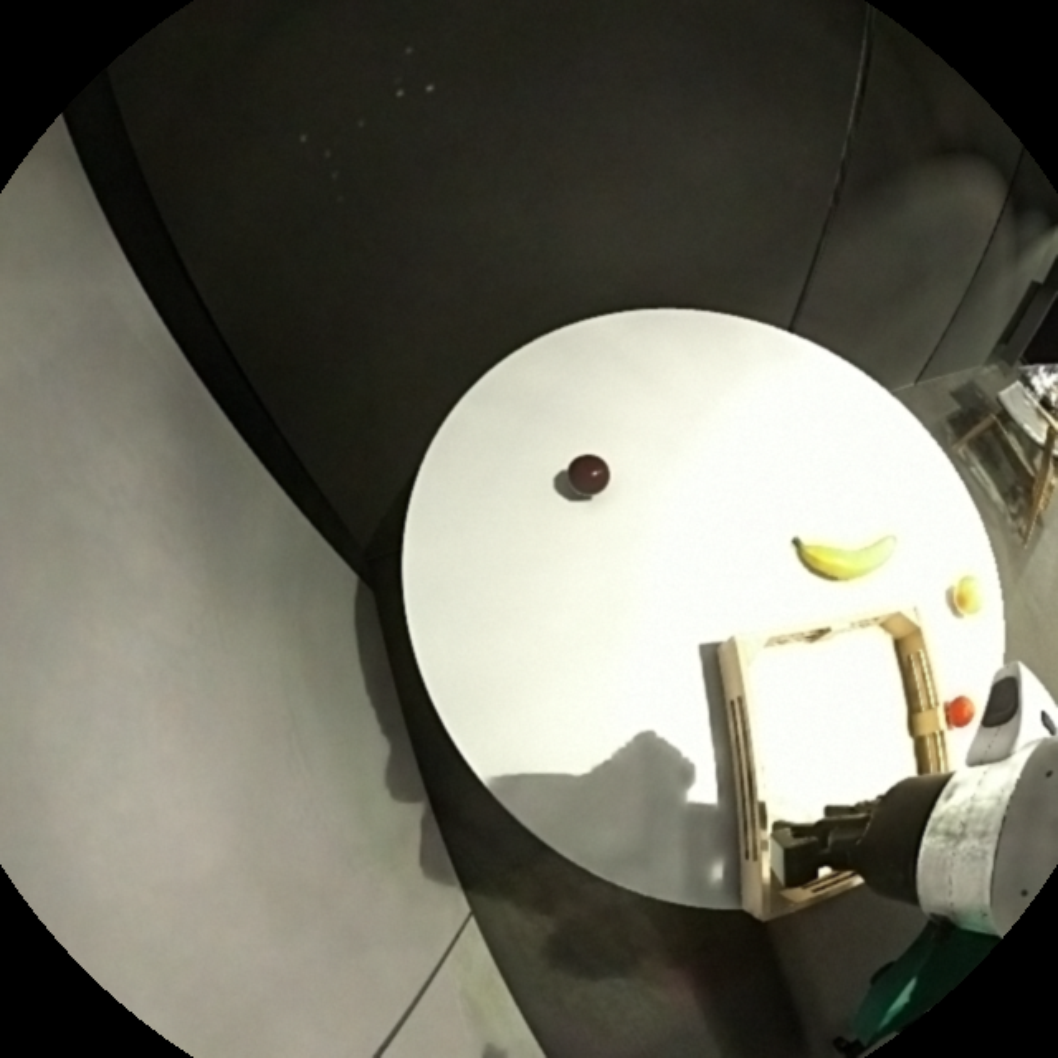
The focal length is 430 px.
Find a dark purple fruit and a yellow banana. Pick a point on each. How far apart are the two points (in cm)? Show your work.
Dark purple fruit: at (586, 481), depth ≈ 50.9 cm
Yellow banana: at (863, 561), depth ≈ 43.6 cm
Offset in the image plane ≈ 37.3 cm
Depth offset = 50.9 - 43.6 = 7.3 cm
Distance = √(offset in the image plane² + depth offset²) = √(37.3² + 7.3²) = 38.0 cm
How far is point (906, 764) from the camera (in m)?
0.323
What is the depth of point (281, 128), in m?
0.358
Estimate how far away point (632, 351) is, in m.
0.705
